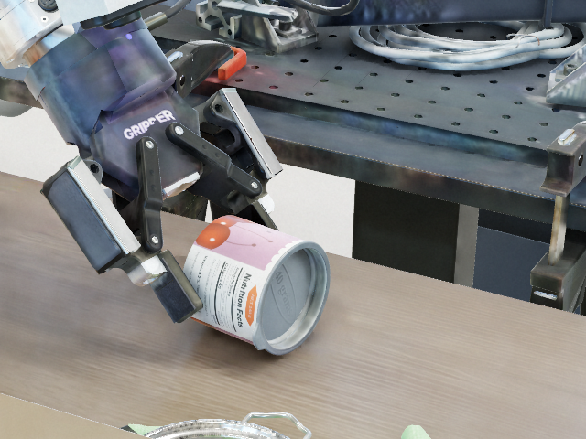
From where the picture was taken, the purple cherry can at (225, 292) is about 1.1 m away.
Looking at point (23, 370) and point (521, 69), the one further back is point (521, 69).
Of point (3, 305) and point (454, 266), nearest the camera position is point (3, 305).
